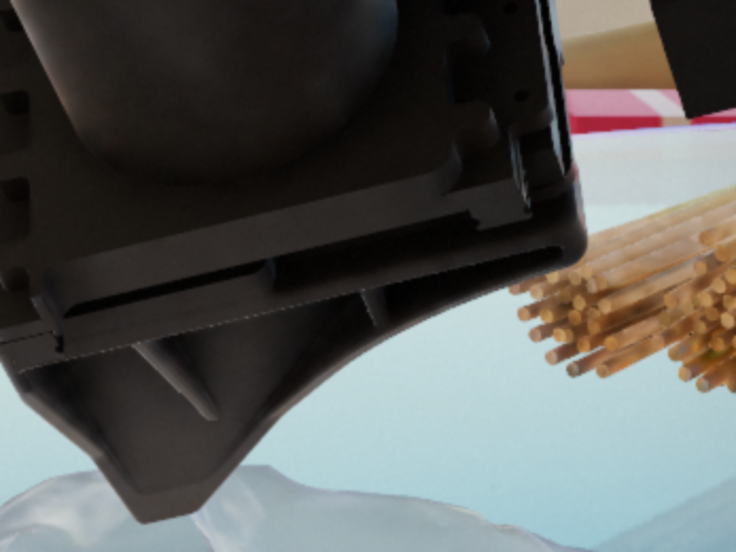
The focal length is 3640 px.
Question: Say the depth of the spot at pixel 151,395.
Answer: 64.0 cm

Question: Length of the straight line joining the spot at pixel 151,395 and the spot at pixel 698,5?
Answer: 15.0 cm

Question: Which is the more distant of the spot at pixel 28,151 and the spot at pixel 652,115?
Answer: the spot at pixel 652,115

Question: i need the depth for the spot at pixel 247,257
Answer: 58.1 cm

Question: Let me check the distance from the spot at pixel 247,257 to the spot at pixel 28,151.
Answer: 4.4 cm

